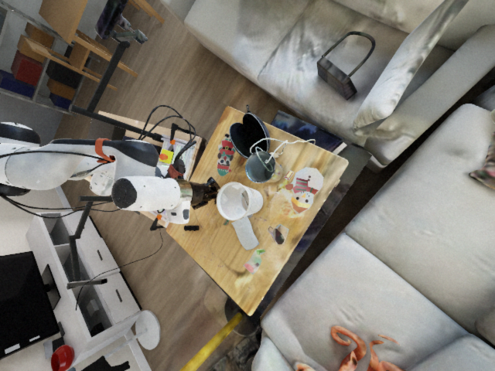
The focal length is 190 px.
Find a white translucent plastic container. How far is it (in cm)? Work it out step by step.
Position in the image: (236, 210)
Opposite edges: (216, 201), (262, 201)
Size in the image = 262 - 216 = 46 px
Real size ≈ 15.5 cm
Depth = focal length · real size / size in the image = 190 · 15.5 / 46 = 64.0 cm
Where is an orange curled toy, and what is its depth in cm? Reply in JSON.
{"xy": [348, 365], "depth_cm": 85.3}
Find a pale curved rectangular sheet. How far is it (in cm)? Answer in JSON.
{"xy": [244, 232], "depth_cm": 67.5}
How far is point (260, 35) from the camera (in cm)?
139.4
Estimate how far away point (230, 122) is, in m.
0.759
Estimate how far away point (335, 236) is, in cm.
141.0
